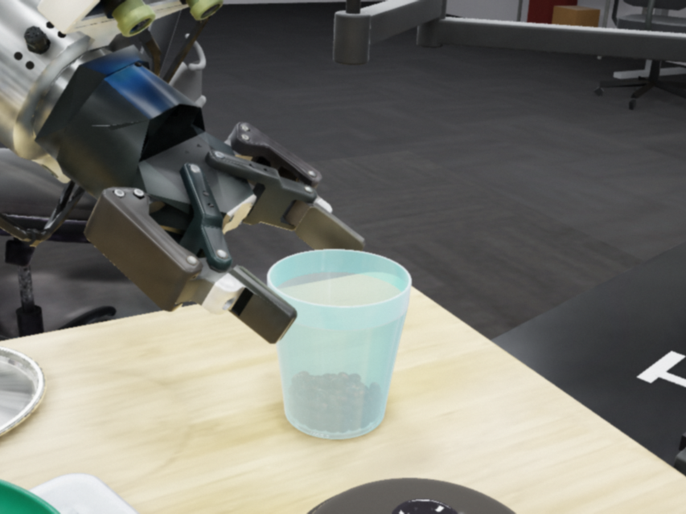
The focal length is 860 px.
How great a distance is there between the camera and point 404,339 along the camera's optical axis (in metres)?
0.56

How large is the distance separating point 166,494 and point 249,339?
0.16 meters

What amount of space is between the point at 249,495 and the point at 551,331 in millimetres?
374

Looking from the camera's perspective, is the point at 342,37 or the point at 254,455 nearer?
the point at 254,455

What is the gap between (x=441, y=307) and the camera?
0.60 m

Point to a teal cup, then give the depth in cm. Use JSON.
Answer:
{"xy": [340, 301], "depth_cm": 48.6}

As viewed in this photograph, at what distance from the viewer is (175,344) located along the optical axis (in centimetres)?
54.1

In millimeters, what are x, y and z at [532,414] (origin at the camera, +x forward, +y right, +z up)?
(481, 107, -88)

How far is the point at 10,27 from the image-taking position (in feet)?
1.38

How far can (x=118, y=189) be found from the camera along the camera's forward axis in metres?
0.40

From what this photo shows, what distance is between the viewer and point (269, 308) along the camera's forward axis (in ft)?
1.32

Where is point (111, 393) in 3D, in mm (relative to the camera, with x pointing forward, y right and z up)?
(487, -131, -77)

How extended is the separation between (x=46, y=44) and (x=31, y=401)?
0.19 m

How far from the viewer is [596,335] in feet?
2.31

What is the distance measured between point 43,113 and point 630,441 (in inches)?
13.83

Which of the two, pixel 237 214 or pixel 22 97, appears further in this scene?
pixel 237 214

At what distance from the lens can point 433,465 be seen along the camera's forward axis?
434 mm

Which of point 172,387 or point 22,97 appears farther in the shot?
point 172,387
